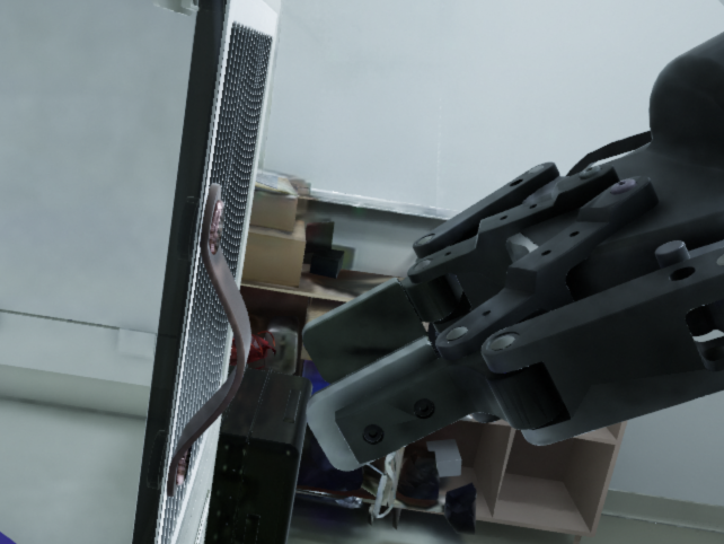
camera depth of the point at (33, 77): 390 mm
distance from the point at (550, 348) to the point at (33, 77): 338 mm
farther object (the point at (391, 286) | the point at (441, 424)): the point at (391, 286)
